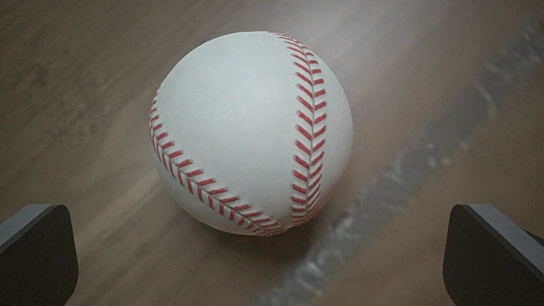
- How far away from the viewer does the white baseball at x=262, y=117 sit (mm)?
- 118 mm
- Please give distance of the white baseball at x=262, y=117 from the spot at pixel x=111, y=147. [mm]
- 104 mm
- How far does the camera sit from the spot at pixel x=188, y=267 (mm)?
- 180 mm
- How far away does the spot at pixel x=520, y=87 sit from the point where this was shot (mm)?
- 197 mm
- What distance is the spot at pixel x=393, y=244 from the camera at (mm)?
- 182 mm
- distance camera the spot at pixel x=331, y=138
[mm]
- 128 mm
- I want to know how far the spot at pixel x=111, y=147 is from the camera. [mm]
- 192 mm
- What depth does the camera see the spot at pixel x=360, y=146 at (mm)?
- 191 mm
